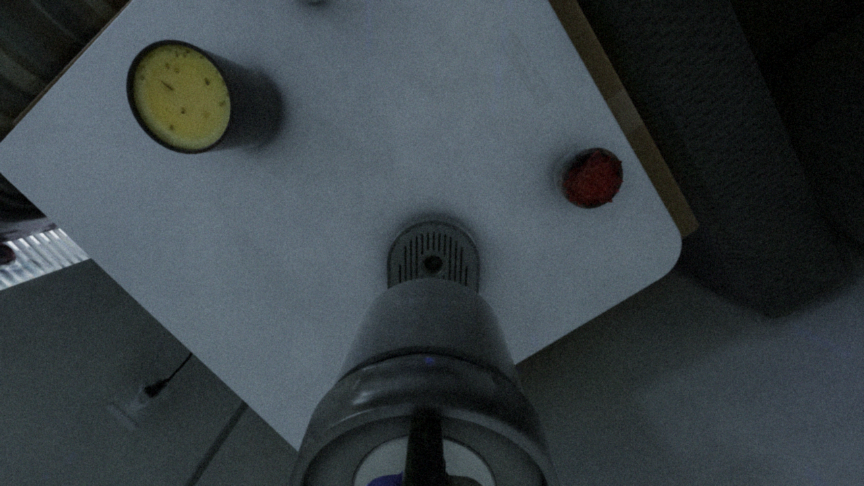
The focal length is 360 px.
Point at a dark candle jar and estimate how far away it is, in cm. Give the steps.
Pixel: (240, 105)
Endpoints: (180, 153), (220, 55)
Apparent size = √((220 − 180)² + (153 − 55)²) = 106 px
True size ≈ 9.0 cm
Depth = focal length × true size / apparent size = 360 × 9.0 / 106 = 30.6 cm
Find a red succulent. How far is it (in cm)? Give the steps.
Pixel: (575, 183)
Endpoints: (586, 147), (590, 208)
Apparent size = √((590 − 586)² + (208 − 147)²) = 61 px
True size ≈ 6.1 cm
Depth = focal length × true size / apparent size = 360 × 6.1 / 61 = 36.0 cm
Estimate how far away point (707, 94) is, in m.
0.43
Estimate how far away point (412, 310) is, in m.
0.20
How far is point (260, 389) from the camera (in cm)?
50.7
